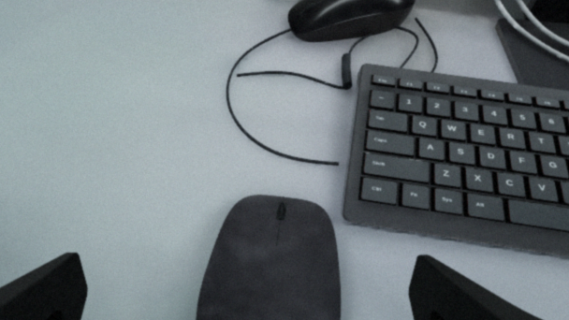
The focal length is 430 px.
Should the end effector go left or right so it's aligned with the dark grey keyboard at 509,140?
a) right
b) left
a

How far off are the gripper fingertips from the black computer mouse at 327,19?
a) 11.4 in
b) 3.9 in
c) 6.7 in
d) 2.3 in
a

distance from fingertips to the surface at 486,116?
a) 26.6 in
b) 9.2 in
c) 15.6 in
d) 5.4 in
b

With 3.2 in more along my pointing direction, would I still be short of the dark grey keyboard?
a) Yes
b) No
a

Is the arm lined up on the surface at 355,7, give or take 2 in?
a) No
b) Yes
a

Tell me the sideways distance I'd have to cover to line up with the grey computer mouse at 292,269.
right 0.6 in

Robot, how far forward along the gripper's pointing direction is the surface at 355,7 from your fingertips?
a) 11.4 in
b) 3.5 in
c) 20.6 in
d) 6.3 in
a

